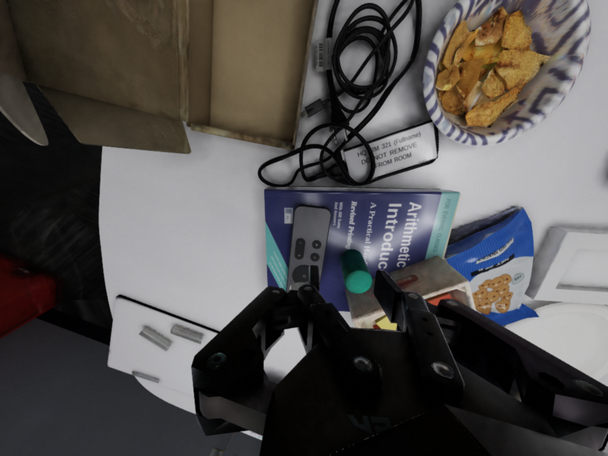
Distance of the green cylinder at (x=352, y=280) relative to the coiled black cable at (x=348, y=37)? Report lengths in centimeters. 25.3 centimetres
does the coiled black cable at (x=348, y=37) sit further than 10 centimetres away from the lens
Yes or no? yes
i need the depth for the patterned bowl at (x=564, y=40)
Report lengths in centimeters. 19.9 centimetres
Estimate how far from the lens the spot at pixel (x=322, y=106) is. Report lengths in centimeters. 24.9 centimetres
